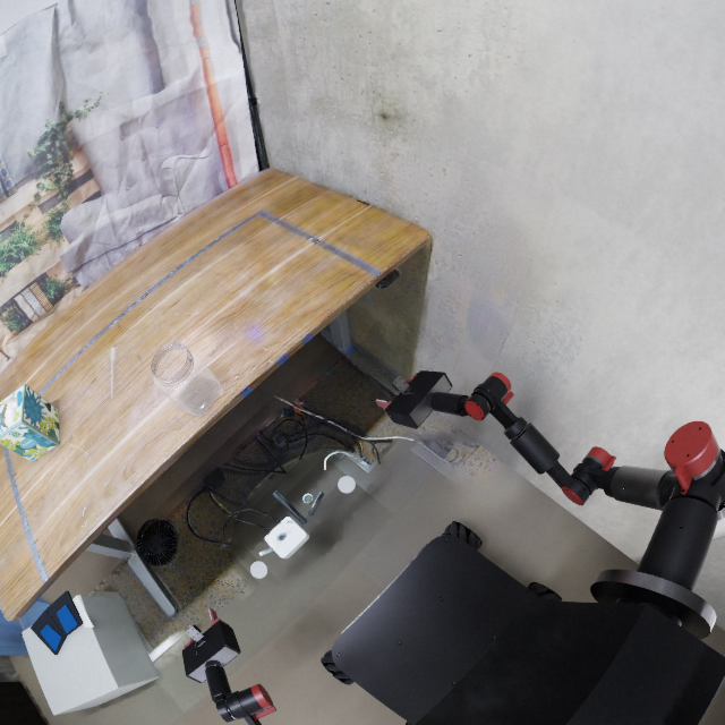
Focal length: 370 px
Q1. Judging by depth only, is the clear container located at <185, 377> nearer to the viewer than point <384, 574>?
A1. Yep.

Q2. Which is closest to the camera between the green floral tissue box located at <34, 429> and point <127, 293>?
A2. Closer: the green floral tissue box located at <34, 429>

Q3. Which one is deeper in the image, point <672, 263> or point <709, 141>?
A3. Looks like point <672, 263>.

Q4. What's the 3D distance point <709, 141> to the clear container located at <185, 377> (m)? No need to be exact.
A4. About 0.98 m.

